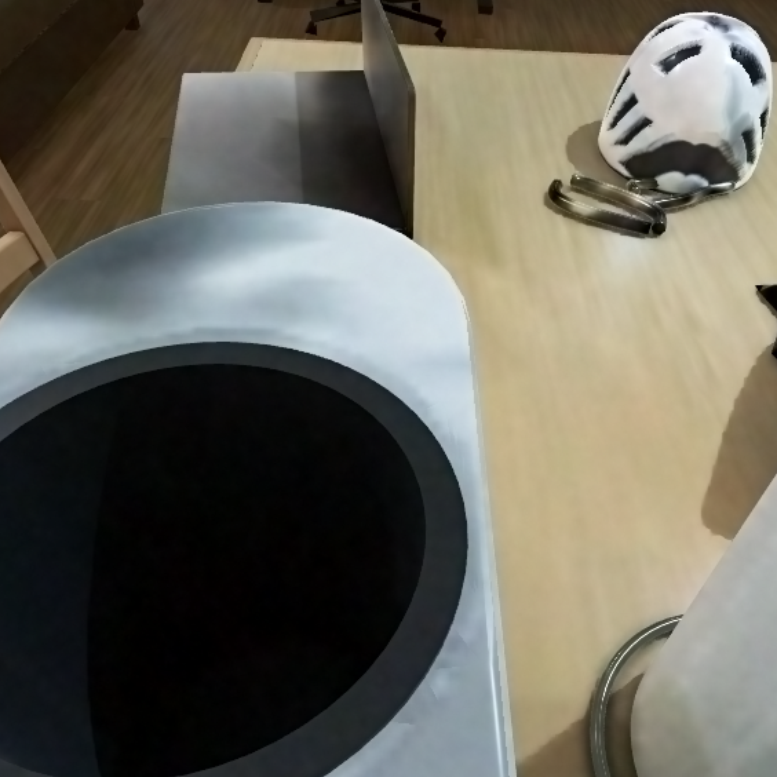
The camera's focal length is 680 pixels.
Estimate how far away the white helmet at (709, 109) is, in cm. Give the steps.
Actual size ≈ 16.5 cm
Edge pixels: (617, 81), (767, 127)
Size in pixels = sqrt((767 - 617)^2 + (127 - 81)^2) = 157 px
Depth = focal length * actual size / size in pixels = 680 * 16.5 / 157 = 71.5 cm
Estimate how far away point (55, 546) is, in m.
0.190
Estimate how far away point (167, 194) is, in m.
0.653
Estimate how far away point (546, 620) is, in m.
0.394
